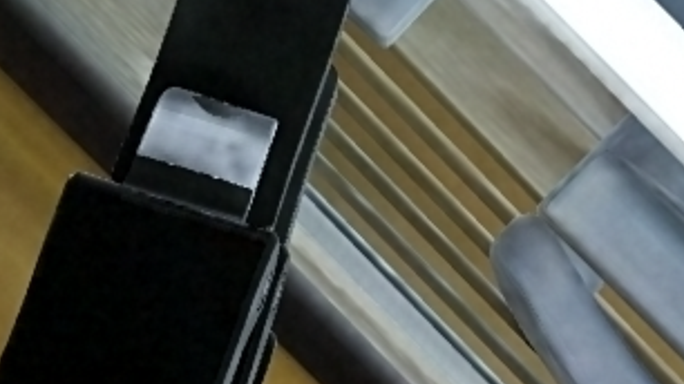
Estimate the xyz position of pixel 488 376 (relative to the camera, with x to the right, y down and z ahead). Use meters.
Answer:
(0.030, 0.038, 1.004)

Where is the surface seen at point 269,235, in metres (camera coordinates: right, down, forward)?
(-0.009, 0.005, 0.613)

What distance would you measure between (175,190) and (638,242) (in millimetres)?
85

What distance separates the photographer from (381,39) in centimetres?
67.7

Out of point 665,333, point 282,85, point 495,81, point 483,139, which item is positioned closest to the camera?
point 282,85

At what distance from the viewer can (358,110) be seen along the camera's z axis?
0.902m

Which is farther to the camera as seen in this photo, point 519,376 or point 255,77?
point 519,376

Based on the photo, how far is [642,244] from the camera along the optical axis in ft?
2.244

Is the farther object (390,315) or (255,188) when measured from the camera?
(390,315)

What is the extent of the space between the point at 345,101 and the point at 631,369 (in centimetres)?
16.6

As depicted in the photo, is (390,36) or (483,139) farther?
(483,139)

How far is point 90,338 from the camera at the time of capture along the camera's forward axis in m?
0.598

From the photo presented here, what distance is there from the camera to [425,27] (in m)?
0.785

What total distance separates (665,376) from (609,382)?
0.128 metres

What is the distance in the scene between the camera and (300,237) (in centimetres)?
101.3

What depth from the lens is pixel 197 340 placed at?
1.967 ft

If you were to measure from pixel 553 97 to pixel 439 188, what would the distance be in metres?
0.146

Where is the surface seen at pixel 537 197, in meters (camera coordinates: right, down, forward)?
(0.033, 0.001, 0.844)

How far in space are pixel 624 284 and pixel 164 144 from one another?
84 mm

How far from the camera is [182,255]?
608 mm

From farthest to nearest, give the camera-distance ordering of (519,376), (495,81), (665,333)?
(519,376)
(495,81)
(665,333)

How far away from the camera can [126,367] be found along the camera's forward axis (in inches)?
23.45

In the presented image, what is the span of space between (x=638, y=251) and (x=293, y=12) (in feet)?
0.220
